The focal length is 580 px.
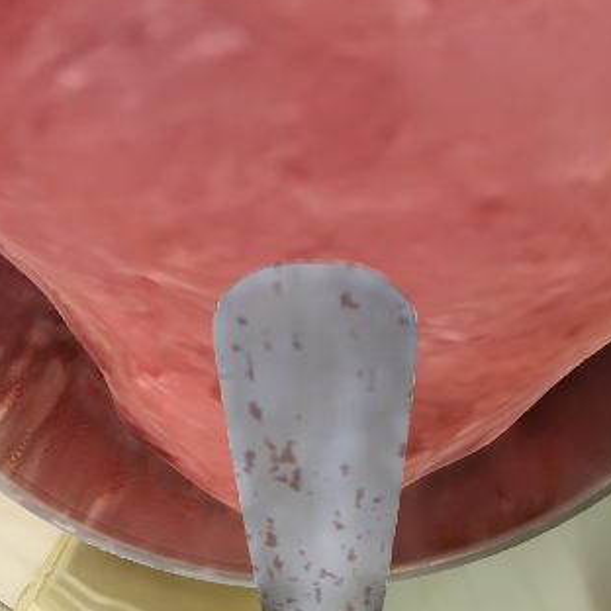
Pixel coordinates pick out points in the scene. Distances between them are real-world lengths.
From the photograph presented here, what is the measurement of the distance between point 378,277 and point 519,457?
15.2 centimetres

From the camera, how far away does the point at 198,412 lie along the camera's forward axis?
5.36 inches

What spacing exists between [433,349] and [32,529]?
0.555ft

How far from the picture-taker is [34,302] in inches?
6.43

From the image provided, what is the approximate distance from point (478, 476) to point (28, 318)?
0.15 meters

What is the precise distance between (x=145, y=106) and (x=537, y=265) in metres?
0.07

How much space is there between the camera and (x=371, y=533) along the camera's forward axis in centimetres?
7.3

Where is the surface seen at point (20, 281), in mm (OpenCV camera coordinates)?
(-86, -6, 160)

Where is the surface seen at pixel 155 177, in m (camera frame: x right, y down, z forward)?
(-0.023, -0.019, 0.085)

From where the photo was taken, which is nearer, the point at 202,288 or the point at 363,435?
the point at 363,435

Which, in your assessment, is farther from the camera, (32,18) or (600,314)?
(600,314)

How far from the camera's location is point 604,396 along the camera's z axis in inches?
6.75

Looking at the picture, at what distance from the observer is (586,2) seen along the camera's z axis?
69 mm

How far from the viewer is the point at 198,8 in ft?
0.22

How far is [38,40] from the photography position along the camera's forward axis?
68mm

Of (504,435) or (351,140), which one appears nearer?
(351,140)

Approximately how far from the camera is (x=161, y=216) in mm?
91
